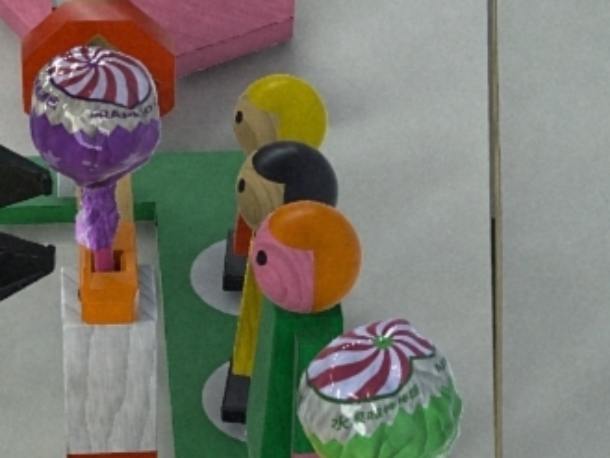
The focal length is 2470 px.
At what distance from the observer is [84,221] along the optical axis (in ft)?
1.671

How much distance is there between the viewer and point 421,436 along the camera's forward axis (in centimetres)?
39.8

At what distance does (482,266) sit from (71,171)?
39.3 cm

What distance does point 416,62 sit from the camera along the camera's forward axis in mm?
962

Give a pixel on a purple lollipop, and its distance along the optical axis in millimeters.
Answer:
(99, 110), 480 millimeters

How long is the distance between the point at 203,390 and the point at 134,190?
0.108m

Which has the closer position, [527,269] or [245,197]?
[245,197]

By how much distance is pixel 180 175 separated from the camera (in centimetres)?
88.5

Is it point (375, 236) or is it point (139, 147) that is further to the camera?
point (375, 236)

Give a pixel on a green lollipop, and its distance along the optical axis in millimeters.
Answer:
[358,421], 397 millimeters

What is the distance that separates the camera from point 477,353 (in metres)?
0.828

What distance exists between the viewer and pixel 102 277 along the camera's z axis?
20.29 inches

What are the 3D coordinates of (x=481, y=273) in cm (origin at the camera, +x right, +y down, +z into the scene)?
(6.1, 1.5, 86.1)

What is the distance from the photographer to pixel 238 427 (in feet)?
2.567

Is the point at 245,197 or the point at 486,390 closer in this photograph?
the point at 245,197

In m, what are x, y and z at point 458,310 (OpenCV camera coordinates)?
(0.053, 0.028, 0.845)

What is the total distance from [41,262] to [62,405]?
20.9cm

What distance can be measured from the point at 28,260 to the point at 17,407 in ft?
0.690

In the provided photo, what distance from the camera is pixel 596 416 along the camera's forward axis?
80.5 cm
